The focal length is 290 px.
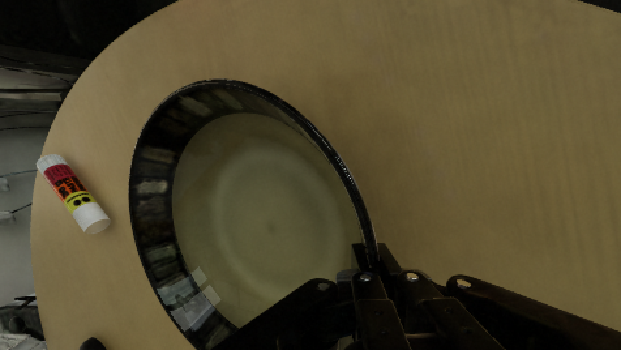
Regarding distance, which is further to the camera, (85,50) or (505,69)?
(85,50)

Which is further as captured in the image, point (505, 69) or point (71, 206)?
point (71, 206)

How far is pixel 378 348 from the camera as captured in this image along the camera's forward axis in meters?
0.072

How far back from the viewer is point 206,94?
173 mm

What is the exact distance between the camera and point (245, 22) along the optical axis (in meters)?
0.238

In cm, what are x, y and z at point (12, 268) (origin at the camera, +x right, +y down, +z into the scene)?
(-130.6, 41.5, 126.0)

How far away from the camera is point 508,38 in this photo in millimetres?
165

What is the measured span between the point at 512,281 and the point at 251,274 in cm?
18.7

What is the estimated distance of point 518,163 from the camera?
0.170m

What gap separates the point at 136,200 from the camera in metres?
0.224

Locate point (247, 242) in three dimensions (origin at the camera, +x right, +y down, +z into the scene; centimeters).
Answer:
(-5.2, 5.6, 23.6)

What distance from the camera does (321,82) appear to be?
21.7 cm

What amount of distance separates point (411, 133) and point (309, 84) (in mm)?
82

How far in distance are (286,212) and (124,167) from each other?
238 millimetres

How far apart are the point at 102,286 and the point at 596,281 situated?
54.1cm

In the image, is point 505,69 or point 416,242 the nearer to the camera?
point 505,69

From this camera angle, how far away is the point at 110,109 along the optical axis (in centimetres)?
33.4
